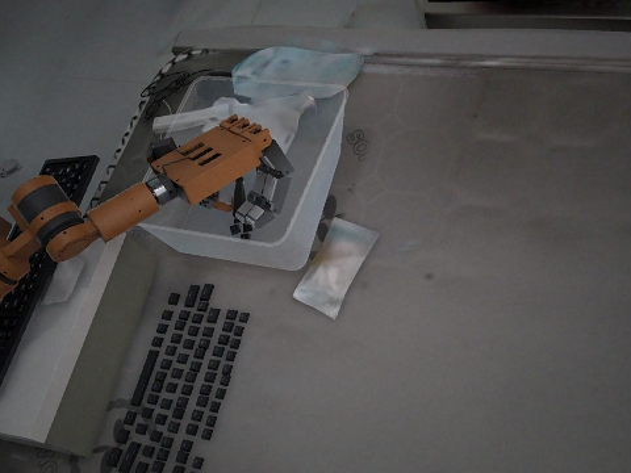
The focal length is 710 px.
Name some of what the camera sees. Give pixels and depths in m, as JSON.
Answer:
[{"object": "white sachet", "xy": [331, 288], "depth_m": 1.112}]

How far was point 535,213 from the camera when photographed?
1069mm

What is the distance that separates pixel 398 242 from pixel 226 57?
0.586 meters

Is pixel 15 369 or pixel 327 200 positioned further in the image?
pixel 327 200

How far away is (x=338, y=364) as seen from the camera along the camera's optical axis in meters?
1.057

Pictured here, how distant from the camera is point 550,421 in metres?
0.923

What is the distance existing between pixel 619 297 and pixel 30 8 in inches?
92.52

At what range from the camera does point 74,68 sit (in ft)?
7.701

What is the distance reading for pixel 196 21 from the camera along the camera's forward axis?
226.5cm

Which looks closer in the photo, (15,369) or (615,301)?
(615,301)

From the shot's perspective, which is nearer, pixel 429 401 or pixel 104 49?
pixel 429 401

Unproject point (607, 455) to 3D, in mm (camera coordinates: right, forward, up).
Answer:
(366, 882, -274)

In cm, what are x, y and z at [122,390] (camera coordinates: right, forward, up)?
(-30.9, 115.6, -24.8)

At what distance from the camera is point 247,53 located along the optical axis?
1.432 meters

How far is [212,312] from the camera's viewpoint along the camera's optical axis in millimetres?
1163

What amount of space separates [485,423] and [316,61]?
736mm

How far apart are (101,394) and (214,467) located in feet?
0.755

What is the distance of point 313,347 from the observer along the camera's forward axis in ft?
3.553
